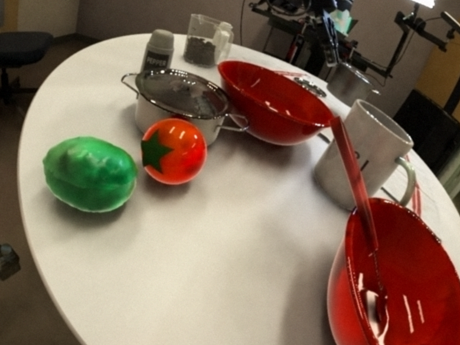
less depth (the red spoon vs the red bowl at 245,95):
The red spoon.
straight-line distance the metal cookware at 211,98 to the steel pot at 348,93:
343 mm.
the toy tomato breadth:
46 mm.
